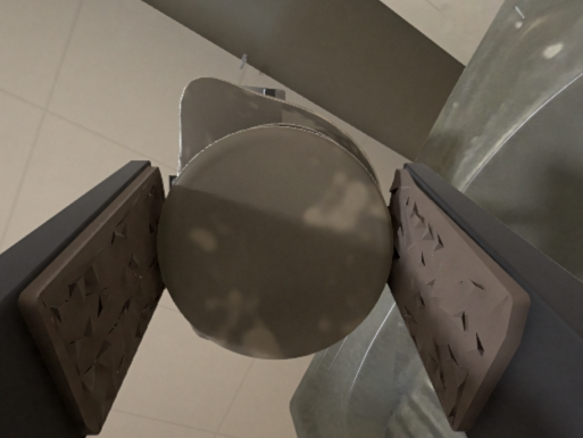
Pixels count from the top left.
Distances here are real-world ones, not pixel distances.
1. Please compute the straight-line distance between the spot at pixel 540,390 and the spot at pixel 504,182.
37.3 centimetres
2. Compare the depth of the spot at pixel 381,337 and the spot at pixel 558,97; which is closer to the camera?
the spot at pixel 558,97
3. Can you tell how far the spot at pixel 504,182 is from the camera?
35.7 centimetres
